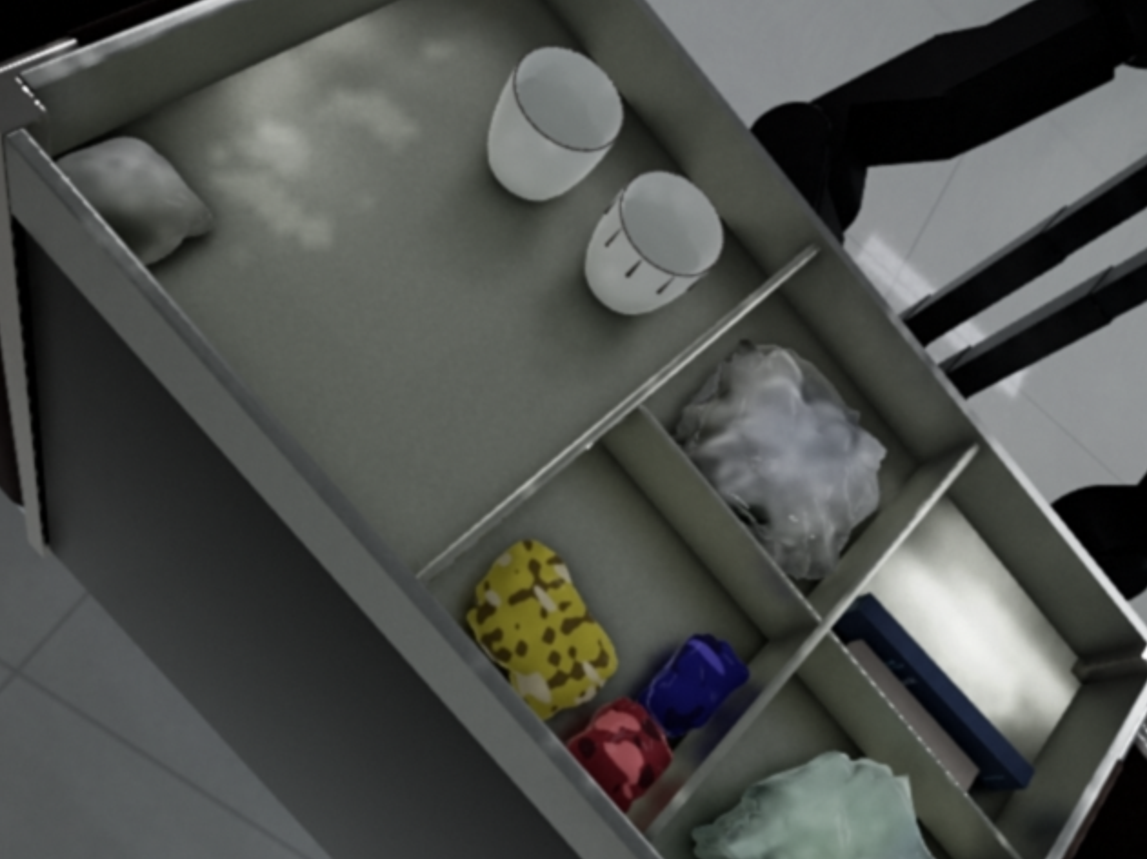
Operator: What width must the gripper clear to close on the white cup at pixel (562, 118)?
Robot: Maybe 7.7 cm.
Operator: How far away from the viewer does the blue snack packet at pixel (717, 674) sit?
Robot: 69.4 cm.
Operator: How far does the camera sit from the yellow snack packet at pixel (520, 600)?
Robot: 65.4 cm.
